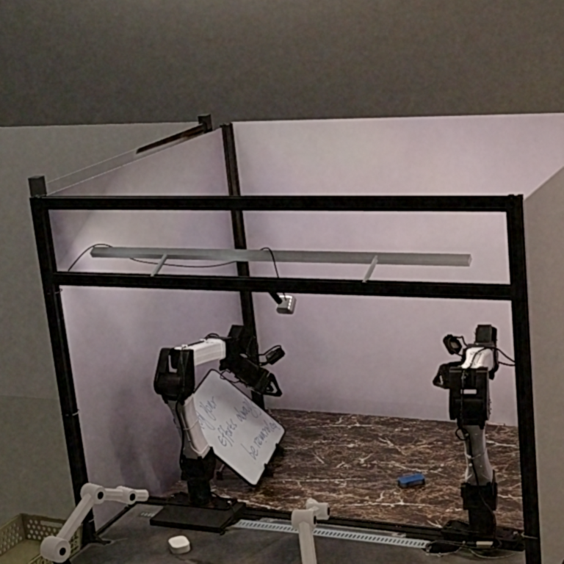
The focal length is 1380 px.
(1) In this picture, how far from the camera is the surface at (231, 346)?
A) 96.5 feet
B) 12.6 feet
C) 24.8 feet
D) 48.9 feet
Solution: B
(2) The surface at (357, 444) vs the surface at (477, 297), which is nearer the lens?
A) the surface at (477, 297)
B) the surface at (357, 444)
Solution: A
(3) What's the distance from my viewpoint to the surface at (338, 496)?
A) 5.4 feet
B) 3.6 feet
C) 12.4 feet
D) 8.2 feet
Solution: C
(4) Give me the depth of the surface at (224, 423).
A) 13.1 feet
B) 23.8 feet
C) 43.2 feet
Solution: A
(5) I want to know how far the surface at (330, 556) is from the camera.
A) 77.5 feet
B) 21.5 feet
C) 11.3 feet
D) 40.8 feet
Solution: C
(6) Find the depth of the surface at (143, 503).
A) 27.4 feet
B) 12.7 feet
Solution: B
(7) How long would a straight line from the surface at (231, 346) to the surface at (143, 503) be?
A) 1.7 feet
B) 2.8 feet
Solution: A
